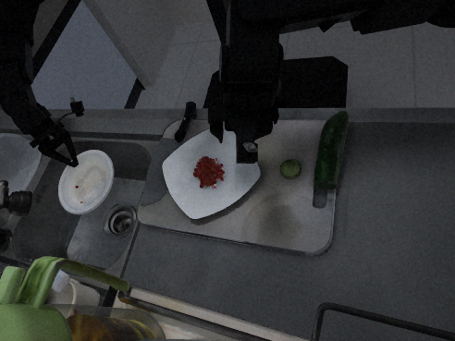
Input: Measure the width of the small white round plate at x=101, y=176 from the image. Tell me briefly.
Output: Looks like 5.9 inches.
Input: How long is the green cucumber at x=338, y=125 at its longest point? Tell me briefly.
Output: Maybe 5.9 inches.
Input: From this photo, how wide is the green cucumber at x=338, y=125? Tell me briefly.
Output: The green cucumber at x=338, y=125: about 1.6 inches.
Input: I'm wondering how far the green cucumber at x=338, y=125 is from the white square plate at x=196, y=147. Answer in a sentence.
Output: It's about 11.1 inches.
